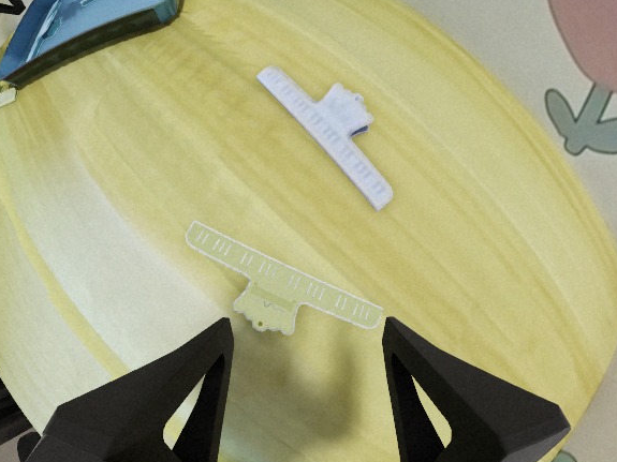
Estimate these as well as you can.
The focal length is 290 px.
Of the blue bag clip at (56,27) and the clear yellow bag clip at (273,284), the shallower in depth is the clear yellow bag clip.
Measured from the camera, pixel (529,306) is 20.6 cm away.
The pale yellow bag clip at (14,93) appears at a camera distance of 19.6 cm.
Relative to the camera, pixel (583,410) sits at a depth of 19.3 cm.
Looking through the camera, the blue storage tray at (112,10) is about 22.2 cm away.
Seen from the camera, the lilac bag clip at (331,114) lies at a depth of 20.4 cm.
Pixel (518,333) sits 20.1 cm from the camera.
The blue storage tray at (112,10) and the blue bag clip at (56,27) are 9.9 cm apart.
